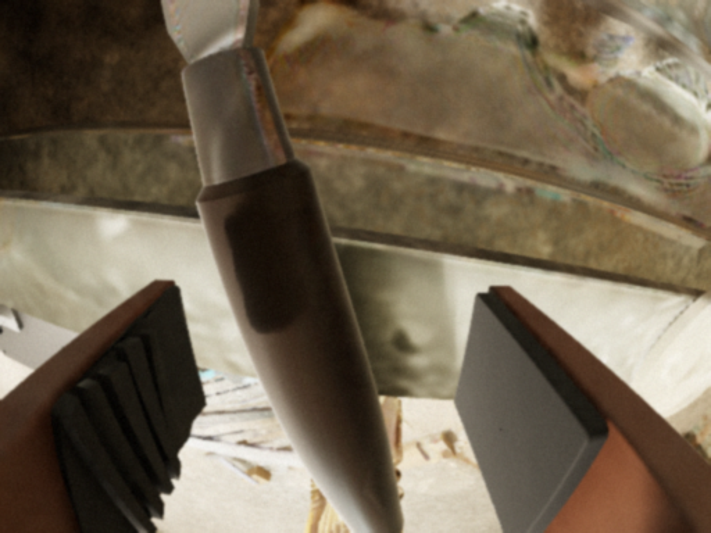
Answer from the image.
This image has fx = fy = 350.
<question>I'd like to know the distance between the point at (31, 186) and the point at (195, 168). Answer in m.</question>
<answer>0.132 metres</answer>
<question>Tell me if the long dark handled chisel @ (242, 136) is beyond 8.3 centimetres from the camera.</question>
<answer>No</answer>
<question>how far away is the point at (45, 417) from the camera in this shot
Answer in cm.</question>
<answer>2.3 centimetres</answer>
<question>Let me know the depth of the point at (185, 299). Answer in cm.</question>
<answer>10.2 centimetres</answer>
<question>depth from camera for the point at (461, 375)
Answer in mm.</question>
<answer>63 millimetres</answer>
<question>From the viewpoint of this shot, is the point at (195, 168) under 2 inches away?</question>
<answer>No</answer>
